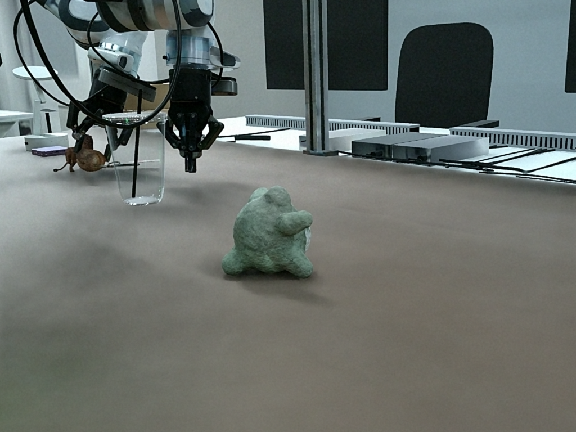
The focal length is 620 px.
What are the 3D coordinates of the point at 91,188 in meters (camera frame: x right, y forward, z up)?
(-0.370, 1.164, 0.052)

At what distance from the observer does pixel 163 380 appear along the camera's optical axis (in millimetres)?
437

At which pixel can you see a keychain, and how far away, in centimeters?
(97, 163), 126.2 centimeters

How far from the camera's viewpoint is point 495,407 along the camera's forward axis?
0.388 meters

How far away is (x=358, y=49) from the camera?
207.2cm

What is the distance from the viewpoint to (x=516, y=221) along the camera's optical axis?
0.822m

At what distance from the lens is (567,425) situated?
367mm

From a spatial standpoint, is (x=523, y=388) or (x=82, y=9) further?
(x=82, y=9)

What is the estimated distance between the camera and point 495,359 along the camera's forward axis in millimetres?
450

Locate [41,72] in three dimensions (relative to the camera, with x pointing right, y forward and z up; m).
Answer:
(-0.689, 1.729, 0.401)

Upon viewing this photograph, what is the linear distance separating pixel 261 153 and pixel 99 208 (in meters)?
0.587

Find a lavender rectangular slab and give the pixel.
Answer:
(44, 153)

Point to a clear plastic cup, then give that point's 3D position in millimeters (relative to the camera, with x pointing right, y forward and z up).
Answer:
(148,154), at (-218, 965, 95)

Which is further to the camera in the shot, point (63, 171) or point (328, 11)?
point (328, 11)

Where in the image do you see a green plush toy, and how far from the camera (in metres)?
(260,236), 0.613 metres

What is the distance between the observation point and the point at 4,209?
1006 mm

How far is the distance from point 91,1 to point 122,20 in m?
0.090

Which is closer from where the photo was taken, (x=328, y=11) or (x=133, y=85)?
(x=133, y=85)

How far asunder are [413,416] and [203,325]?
21.0cm

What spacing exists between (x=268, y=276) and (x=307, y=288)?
0.056m

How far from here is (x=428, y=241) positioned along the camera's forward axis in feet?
2.451
